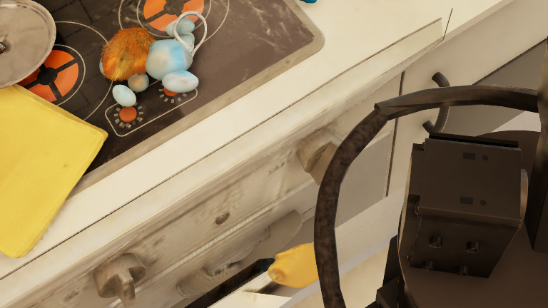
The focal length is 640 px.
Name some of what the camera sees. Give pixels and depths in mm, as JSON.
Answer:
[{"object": "plush toy", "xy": [171, 56], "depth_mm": 462}, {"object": "stove knob", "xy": [118, 283], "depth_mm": 467}]

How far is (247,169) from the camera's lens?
48.6 cm

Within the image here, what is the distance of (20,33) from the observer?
1.673 feet

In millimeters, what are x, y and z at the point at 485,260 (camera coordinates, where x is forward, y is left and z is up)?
(219, -72, -37)

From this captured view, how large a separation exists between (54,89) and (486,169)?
377 millimetres

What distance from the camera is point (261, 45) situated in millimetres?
491

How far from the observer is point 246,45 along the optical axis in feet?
1.613

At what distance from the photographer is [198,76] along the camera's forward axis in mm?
483

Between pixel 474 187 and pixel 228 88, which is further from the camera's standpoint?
pixel 228 88

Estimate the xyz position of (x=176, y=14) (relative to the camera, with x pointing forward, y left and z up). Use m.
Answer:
(0.513, 0.078, 0.112)

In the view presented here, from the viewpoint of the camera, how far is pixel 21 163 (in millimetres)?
456

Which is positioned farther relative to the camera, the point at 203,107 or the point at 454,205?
the point at 203,107

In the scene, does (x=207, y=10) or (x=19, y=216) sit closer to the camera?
(x=19, y=216)

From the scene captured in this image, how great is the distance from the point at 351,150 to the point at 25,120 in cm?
31.1

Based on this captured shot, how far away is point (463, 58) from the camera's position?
55.2cm

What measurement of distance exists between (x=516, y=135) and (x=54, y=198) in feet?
1.022

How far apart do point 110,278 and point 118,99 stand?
131mm

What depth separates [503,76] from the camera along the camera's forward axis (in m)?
0.635
